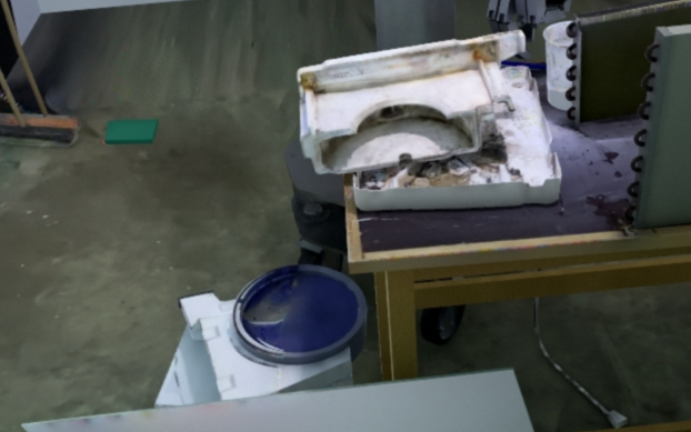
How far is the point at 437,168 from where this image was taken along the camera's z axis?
4.577 ft

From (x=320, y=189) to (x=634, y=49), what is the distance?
2.796ft

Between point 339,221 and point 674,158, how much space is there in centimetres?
110.2

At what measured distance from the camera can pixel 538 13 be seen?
1521mm

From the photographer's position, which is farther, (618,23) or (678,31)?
(618,23)

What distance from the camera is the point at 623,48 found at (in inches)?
54.74

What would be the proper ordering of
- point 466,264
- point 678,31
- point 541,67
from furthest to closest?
1. point 541,67
2. point 466,264
3. point 678,31

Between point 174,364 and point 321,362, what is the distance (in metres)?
0.351

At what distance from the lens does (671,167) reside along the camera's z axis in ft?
3.882

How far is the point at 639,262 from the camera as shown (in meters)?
1.947

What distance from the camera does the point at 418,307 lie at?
1.966 m

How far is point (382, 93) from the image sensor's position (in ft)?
4.623

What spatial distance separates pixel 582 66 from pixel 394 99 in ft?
1.027

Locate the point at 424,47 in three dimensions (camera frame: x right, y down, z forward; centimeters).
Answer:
(12.8, -27.2, 139.2)

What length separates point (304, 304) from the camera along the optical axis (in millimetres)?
1640

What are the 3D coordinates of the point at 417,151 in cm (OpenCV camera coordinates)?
(11.4, -10.3, 137.9)

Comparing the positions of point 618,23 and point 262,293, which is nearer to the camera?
point 618,23
